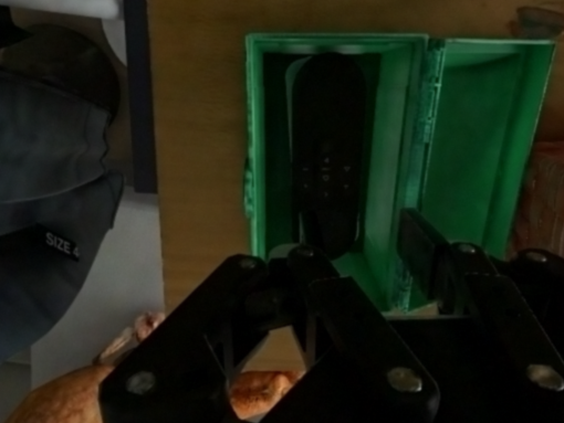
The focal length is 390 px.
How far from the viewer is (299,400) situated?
0.244 feet

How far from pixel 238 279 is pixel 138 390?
40 millimetres

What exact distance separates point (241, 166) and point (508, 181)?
155mm

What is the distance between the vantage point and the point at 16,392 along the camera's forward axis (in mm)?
1261

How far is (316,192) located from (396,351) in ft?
0.476

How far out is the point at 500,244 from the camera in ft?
0.761

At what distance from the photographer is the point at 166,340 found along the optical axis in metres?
0.085

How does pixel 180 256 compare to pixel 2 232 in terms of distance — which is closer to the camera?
pixel 180 256

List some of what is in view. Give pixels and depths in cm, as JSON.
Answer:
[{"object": "black remote", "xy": [322, 147], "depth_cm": 20.5}]

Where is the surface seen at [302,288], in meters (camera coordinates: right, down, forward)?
(0.006, 0.021, 0.107)

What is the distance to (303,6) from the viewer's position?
8.11 inches

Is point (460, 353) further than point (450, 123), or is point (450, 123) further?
point (450, 123)

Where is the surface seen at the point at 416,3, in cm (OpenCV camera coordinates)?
(7.2, -11.2, 20.7)

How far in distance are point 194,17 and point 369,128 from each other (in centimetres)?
11.6

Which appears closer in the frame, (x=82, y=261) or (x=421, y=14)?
(x=421, y=14)

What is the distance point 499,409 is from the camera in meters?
0.070

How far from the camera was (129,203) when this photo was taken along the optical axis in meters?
0.824

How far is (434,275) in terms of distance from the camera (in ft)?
0.439
